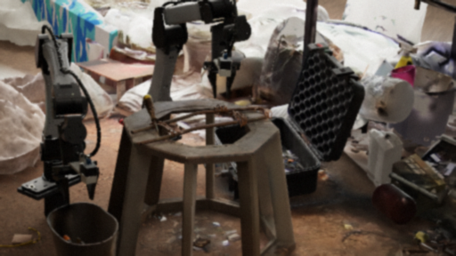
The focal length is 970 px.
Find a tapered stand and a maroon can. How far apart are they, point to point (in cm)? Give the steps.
Tapered stand: at (130, 180), depth ≈ 249.1 cm
Maroon can: at (384, 196), depth ≈ 286.6 cm
Difference in the image plane ≈ 71.5 cm
Depth difference = 286.6 - 249.1 = 37.5 cm
Distance = √(difference in the image plane² + depth difference²) = √(71.5² + 37.5²) = 80.7 cm
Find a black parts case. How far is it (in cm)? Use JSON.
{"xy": [338, 86], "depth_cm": 296.8}
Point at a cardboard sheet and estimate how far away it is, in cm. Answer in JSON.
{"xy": [111, 71], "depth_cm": 370.7}
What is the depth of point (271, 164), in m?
2.613
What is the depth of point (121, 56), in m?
3.798
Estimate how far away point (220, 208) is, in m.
2.892
